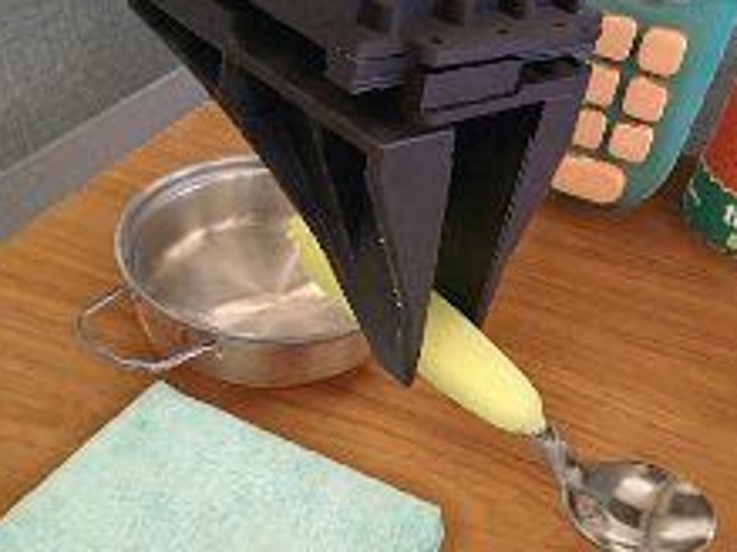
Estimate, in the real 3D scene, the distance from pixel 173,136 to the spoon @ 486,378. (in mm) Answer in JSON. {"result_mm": 227}
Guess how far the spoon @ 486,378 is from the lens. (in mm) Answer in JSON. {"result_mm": 200}
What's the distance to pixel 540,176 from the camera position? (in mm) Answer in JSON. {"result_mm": 198}
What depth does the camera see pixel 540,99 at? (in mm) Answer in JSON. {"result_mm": 179}
